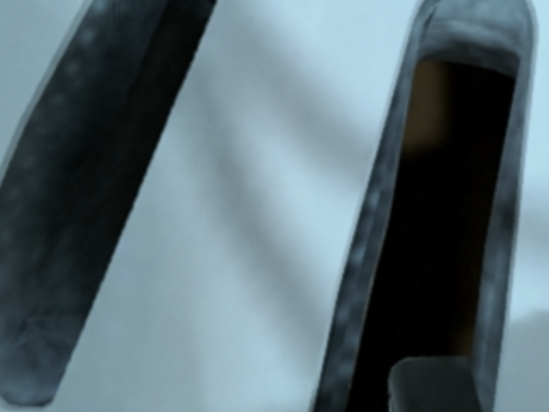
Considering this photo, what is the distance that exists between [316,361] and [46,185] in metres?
0.04

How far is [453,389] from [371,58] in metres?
0.06

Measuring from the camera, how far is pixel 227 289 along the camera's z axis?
210 mm

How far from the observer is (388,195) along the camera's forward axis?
0.684 feet

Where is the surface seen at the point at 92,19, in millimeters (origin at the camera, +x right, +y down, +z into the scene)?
(-19, -20, 209)

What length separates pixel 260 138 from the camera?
206 millimetres

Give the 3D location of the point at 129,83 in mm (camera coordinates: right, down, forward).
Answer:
(-16, -13, 218)

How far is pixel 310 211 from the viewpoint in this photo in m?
0.21

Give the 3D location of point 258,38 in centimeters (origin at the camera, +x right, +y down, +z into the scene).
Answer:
(-0.2, -1.7, 20.5)

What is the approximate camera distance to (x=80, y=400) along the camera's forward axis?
0.22m

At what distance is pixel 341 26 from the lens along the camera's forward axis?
0.667 ft

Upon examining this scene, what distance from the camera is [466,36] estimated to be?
8.32 inches

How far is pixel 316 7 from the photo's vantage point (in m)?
0.20

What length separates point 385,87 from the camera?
0.20 meters
